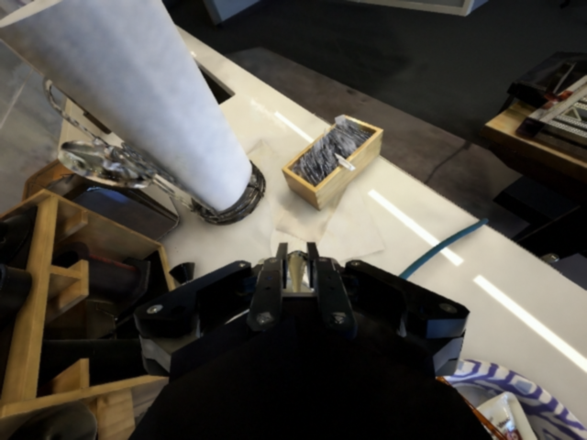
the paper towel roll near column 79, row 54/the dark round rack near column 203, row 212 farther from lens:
The dark round rack.
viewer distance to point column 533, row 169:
19.3 in.
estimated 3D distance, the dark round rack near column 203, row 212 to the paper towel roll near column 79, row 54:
10.4 in.
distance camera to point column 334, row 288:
3.4 in.
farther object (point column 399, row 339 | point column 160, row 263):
Point column 160, row 263.
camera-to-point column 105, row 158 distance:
13.7 in.
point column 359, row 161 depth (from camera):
14.4 in.
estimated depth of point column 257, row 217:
16.0 in.
